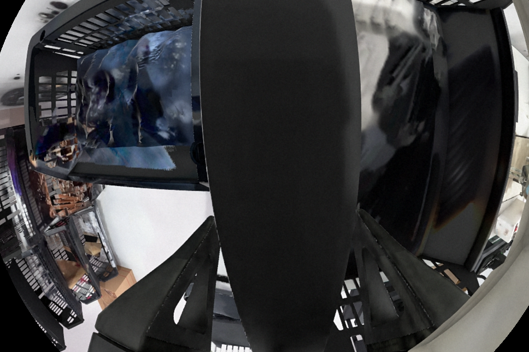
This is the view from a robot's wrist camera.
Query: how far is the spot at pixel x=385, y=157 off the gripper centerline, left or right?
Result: Right 12.2cm
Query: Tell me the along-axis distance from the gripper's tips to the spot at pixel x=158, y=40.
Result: Approx. 29.1cm
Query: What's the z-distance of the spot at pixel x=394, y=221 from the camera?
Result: Approx. 23.8cm
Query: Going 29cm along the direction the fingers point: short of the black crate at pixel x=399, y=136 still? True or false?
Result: False
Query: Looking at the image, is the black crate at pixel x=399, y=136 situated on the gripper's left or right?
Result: Right
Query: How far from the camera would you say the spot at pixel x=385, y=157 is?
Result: Approx. 21.7cm
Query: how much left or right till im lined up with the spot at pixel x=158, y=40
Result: Left 22.7cm
